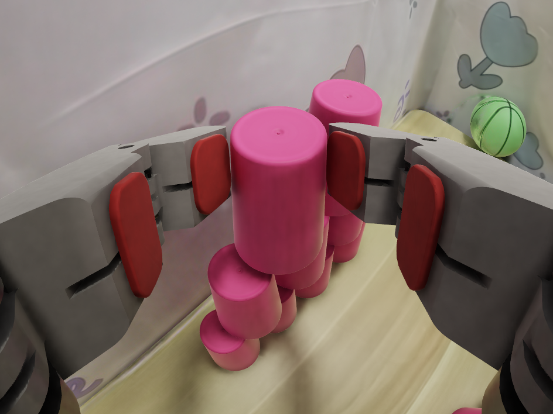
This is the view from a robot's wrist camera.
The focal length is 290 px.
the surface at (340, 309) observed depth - 13.3 inches
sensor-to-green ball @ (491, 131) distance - 17.9 inches
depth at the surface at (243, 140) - 4.9 inches
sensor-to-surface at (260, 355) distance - 12.0 inches
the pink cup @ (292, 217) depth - 5.5 inches
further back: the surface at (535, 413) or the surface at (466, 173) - the surface at (466, 173)
